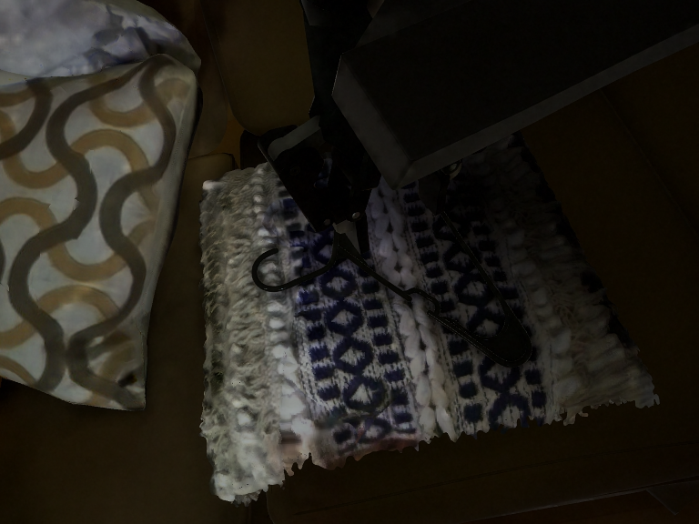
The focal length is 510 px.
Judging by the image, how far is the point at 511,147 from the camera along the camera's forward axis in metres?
0.679

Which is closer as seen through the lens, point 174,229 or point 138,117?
point 138,117

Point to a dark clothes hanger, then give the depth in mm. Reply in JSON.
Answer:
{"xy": [512, 347], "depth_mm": 506}

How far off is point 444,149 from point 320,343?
417 mm

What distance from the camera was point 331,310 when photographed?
0.553 meters

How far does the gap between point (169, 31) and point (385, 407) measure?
1.819 ft

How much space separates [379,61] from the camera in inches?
5.36

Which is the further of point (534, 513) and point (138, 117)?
point (534, 513)

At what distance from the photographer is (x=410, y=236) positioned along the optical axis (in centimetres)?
59.3

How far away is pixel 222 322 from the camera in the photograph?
22.38 inches

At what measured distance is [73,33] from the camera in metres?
0.645

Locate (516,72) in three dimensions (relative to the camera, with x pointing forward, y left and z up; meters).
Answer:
(0.139, -0.046, 0.052)

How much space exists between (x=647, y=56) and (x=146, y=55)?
0.654m

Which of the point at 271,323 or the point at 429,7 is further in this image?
the point at 271,323

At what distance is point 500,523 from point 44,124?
992 mm

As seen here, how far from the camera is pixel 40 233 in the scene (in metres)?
0.602

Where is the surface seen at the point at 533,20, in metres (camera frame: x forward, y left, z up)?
(0.144, -0.052, 0.068)

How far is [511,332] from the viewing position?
1.689 feet
